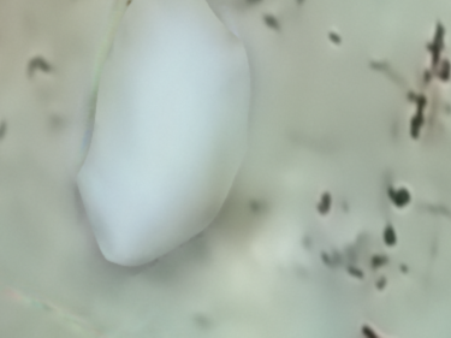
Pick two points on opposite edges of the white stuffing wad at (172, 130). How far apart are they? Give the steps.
True span ≈ 12.2 cm
Edges: (96, 112), (246, 149)
Span in pixels = sqrt((246 - 96)^2 + (149 - 112)^2) = 154 px
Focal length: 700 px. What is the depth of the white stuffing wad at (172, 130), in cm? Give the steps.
Depth = focal length * true span / span in pixels = 700 * 12.2 / 154 = 55.5 cm
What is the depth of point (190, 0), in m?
0.584
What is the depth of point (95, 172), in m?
0.520
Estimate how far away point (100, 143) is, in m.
0.528
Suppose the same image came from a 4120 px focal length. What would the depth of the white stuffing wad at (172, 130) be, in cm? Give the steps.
Depth = focal length * true span / span in pixels = 4120 * 12.2 / 154 = 326.4 cm
